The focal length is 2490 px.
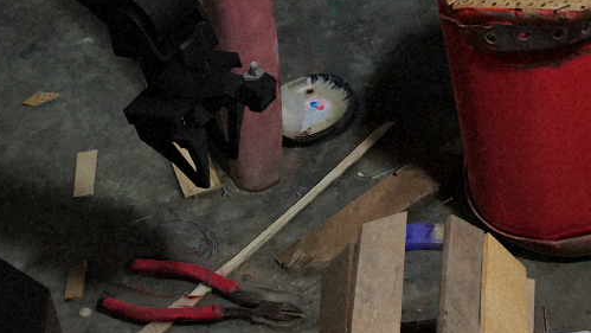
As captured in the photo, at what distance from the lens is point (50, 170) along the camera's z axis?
265.1 centimetres

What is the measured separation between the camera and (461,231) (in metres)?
2.077

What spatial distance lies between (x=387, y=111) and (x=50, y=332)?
636 mm

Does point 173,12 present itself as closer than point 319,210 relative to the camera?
Yes

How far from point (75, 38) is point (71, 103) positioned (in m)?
0.120

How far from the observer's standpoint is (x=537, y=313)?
2221mm

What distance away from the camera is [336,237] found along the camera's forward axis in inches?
97.76

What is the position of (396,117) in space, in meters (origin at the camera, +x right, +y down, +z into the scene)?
(0.106, -0.051, 2.629)

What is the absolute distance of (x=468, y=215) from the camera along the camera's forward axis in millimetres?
2493

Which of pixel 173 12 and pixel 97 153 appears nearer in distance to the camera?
pixel 173 12

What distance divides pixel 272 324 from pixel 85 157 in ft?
1.176

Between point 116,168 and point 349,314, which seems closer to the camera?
point 349,314

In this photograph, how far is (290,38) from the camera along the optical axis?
9.071ft

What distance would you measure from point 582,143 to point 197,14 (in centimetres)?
38.8

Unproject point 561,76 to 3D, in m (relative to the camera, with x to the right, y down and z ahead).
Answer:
(0.244, -0.082, 2.282)

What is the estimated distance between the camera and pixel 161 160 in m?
2.635

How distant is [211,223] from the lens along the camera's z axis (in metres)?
2.544
